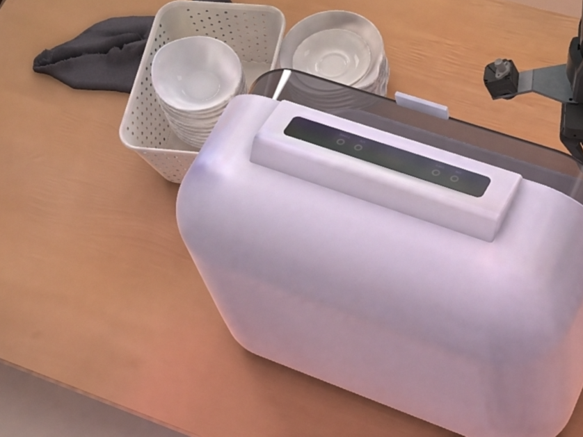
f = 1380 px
the white bowl at (176, 79) span across (cm) = 10
